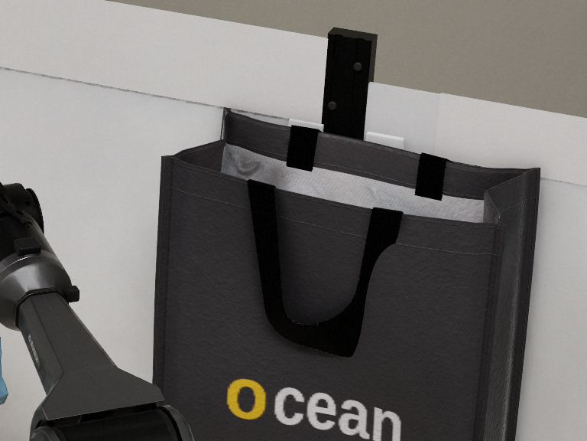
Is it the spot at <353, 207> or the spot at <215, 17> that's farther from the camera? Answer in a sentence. Given the spot at <353, 207> and the spot at <215, 17>, the farther one from the lens is the spot at <215, 17>.
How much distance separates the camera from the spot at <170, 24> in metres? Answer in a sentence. Measured from the camera, the spot at <170, 24> is 1.85 meters away.
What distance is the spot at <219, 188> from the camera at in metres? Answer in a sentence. From the viewpoint of this photo, the spot at <219, 188> is 1.74 meters away.
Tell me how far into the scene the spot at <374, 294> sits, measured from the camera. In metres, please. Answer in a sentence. Along the camera's viewing axis, the spot at <374, 294> is 1.72 meters out.
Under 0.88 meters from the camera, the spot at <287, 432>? No
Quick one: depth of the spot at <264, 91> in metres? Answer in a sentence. The spot at <264, 91> appears at a camera distance of 1.85 meters.
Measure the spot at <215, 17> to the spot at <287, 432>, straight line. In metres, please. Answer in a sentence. The spot at <287, 432> lies at a distance from the spot at <215, 17> of about 1.07 meters.
